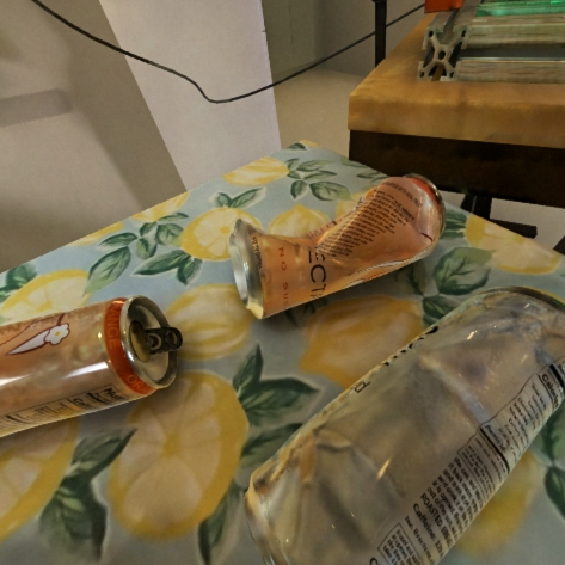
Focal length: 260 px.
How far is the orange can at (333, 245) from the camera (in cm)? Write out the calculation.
Physical size ≈ 15.2 cm
Edges: (234, 273), (446, 215)
Size in the image = sqrt((446 - 234)^2 + (273 - 215)^2) = 220 px
Depth = focal length * physical size / size in the image = 260 * 15.2 / 220 = 18.0 cm
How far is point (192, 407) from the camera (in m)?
0.15
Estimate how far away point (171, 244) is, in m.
0.25
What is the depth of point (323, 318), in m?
0.18
